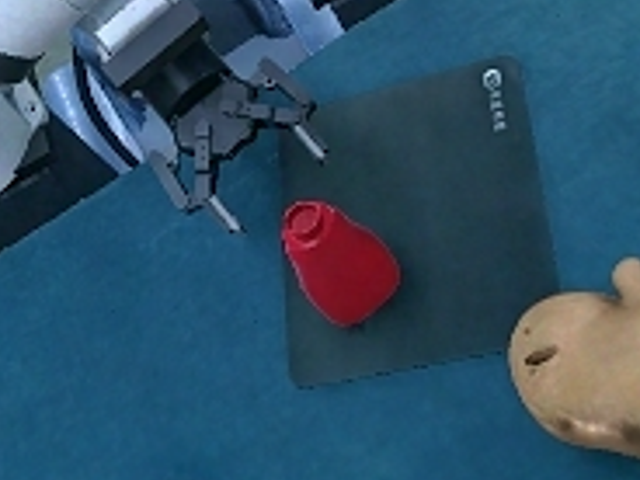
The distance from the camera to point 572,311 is 75.4 cm.
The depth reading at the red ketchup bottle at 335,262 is 84.0 cm.
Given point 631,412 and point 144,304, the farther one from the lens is point 144,304.
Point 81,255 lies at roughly 107.8 cm from the camera.
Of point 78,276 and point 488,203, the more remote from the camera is point 78,276.
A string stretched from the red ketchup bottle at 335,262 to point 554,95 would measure 27.9 cm.
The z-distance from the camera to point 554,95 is 95.4 cm.
